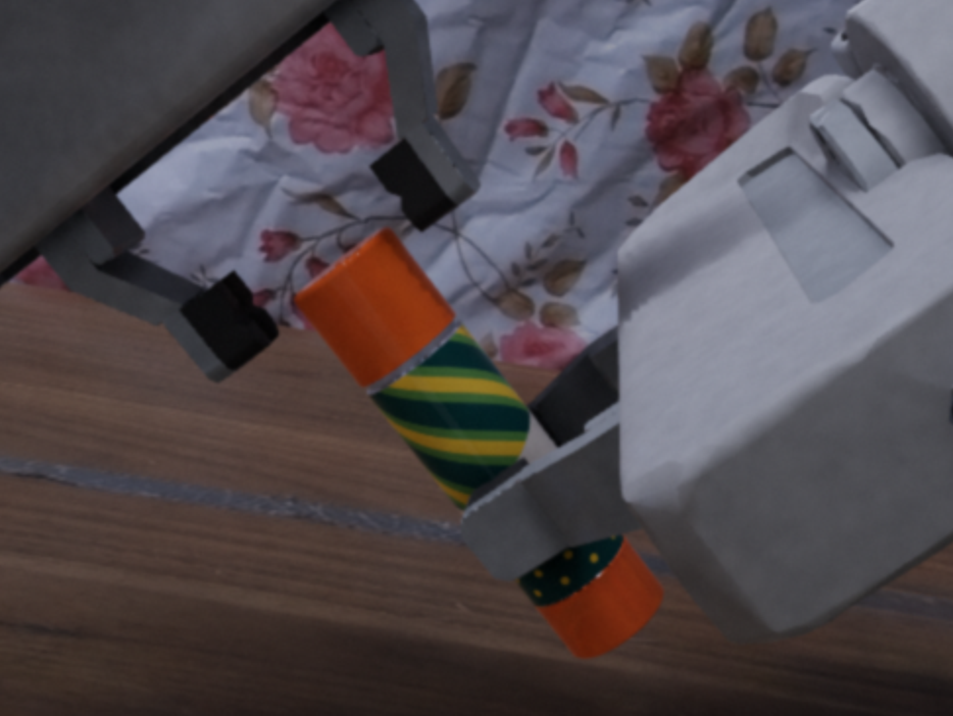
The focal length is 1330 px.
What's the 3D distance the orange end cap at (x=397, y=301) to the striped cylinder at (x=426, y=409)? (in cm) 2.4
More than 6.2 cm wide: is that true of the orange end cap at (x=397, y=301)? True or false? False.
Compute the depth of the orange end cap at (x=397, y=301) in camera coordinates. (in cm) 27.8
